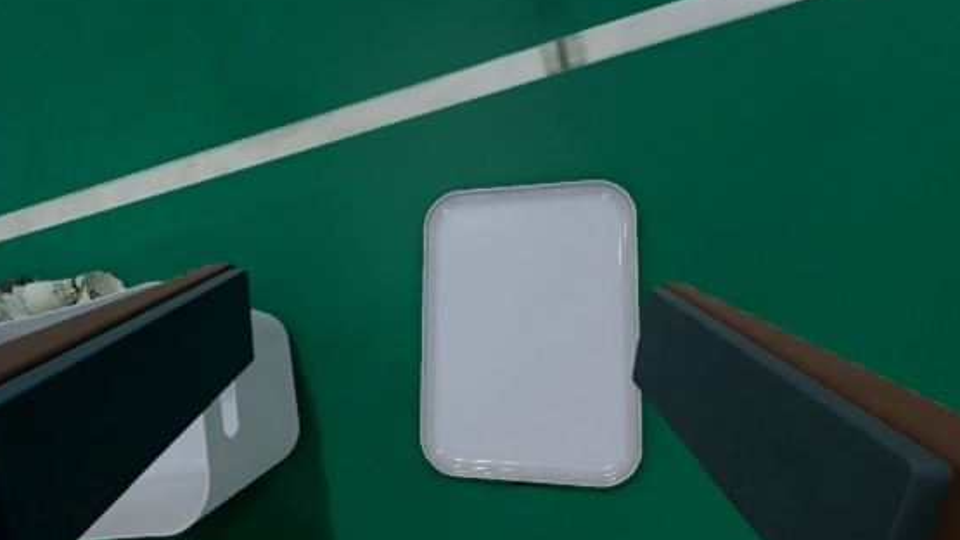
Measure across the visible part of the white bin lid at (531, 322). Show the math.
Real size ≈ 33.9 cm
Edge pixels: (531, 185), (531, 481)
Size in the image = 481 - 185 = 296 px
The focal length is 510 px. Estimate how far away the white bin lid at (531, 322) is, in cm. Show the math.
Depth = focal length · real size / size in the image = 510 · 33.9 / 296 = 58.4 cm
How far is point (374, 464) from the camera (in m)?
0.620
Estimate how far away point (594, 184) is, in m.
0.574
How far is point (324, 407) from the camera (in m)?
0.646
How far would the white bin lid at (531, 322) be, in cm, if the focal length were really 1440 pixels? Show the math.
Depth = focal length · real size / size in the image = 1440 · 33.9 / 296 = 164.9 cm
